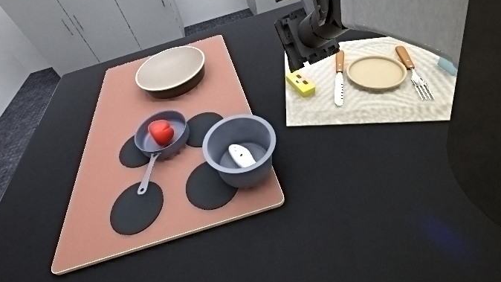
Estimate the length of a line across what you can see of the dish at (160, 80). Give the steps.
Physical size ≈ 19.0 cm
Edges: (139, 86), (204, 60)
Apparent size = √((204 - 139)² + (86 - 60)²) = 70 px
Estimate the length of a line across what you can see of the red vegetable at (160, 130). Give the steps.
Physical size ≈ 5.5 cm
Edges: (154, 121), (169, 142)
Apparent size = √((169 - 154)² + (142 - 121)²) = 26 px
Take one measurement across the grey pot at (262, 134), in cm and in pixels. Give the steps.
Physical size ≈ 13.4 cm
Edges: (218, 121), (268, 175)
Apparent size = √((268 - 218)² + (175 - 121)²) = 74 px
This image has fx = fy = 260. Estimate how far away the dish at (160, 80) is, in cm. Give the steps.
Depth = focal length · physical size / apparent size = 260 · 19.0 / 70 = 70.6 cm
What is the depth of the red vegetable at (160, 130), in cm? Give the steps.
Depth = focal length · physical size / apparent size = 260 · 5.5 / 26 = 55.0 cm
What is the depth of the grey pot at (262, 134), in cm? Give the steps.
Depth = focal length · physical size / apparent size = 260 · 13.4 / 74 = 47.1 cm
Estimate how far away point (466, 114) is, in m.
0.142
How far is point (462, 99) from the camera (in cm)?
14.2
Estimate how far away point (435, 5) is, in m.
0.172
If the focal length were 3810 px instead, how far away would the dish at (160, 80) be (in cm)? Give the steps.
Depth = focal length · physical size / apparent size = 3810 · 19.0 / 70 = 1034.1 cm
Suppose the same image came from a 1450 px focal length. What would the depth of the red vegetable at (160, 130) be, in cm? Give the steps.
Depth = focal length · physical size / apparent size = 1450 · 5.5 / 26 = 306.7 cm
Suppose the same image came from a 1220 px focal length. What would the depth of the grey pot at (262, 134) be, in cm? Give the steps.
Depth = focal length · physical size / apparent size = 1220 · 13.4 / 74 = 220.9 cm
